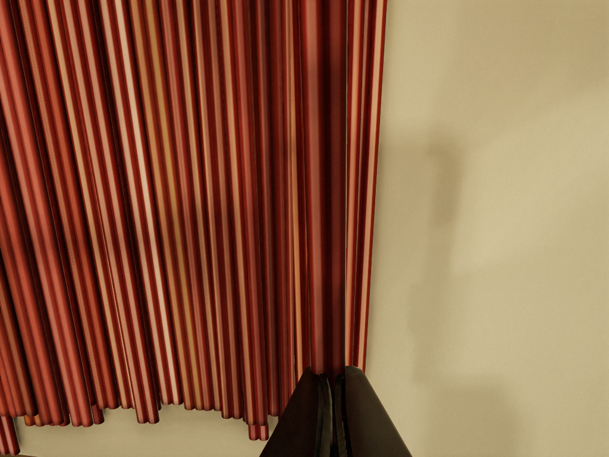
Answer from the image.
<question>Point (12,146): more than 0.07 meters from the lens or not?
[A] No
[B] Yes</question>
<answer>B</answer>
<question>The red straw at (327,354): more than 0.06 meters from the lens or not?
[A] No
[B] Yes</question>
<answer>B</answer>
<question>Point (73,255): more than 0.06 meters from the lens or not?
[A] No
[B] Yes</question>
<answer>B</answer>
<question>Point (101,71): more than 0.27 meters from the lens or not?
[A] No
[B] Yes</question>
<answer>A</answer>
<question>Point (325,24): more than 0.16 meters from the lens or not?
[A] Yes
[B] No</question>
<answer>B</answer>
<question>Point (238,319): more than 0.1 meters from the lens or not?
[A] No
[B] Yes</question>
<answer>B</answer>
